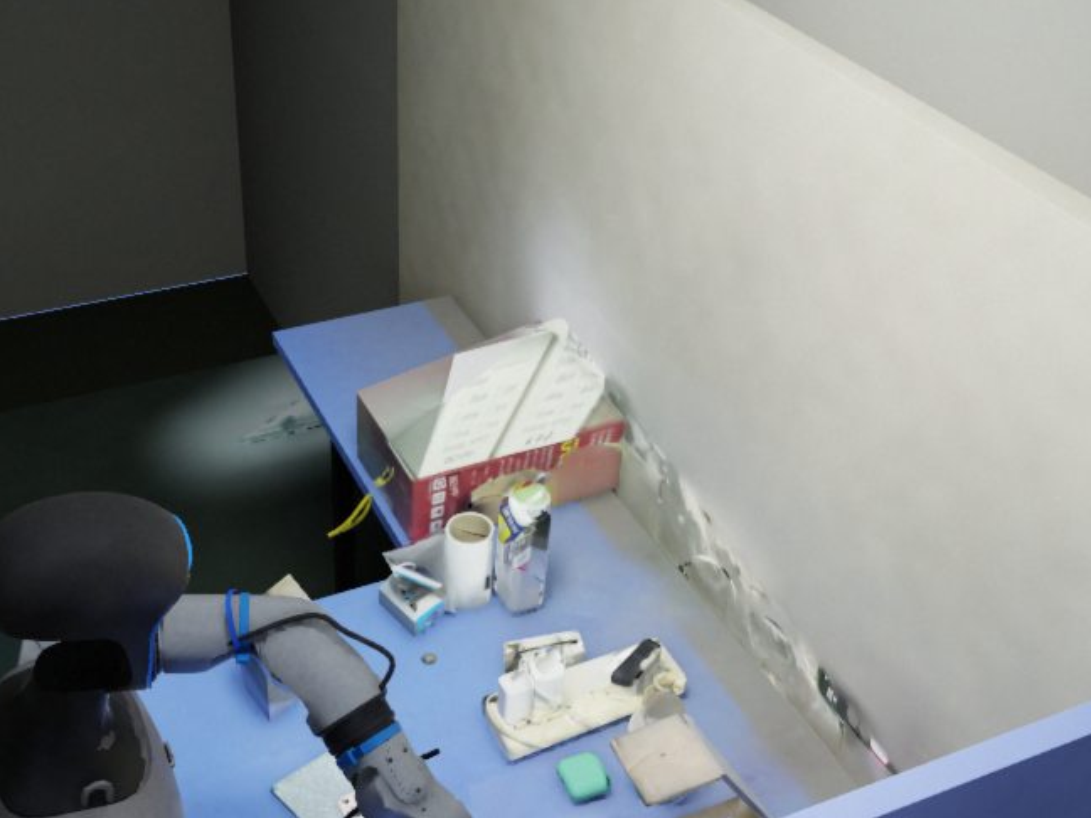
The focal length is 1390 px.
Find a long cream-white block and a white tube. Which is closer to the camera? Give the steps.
Long cream-white block: at (571, 699), depth: about 149.9 cm
White tube: at (472, 532), depth: about 165.0 cm
Depths: 149.9 < 165.0
Closer to the camera: long cream-white block
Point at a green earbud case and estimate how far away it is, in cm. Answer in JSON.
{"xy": [580, 785], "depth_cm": 141.4}
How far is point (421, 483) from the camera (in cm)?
167.7
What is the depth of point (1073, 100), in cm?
104.8
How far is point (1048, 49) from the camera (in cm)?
106.0
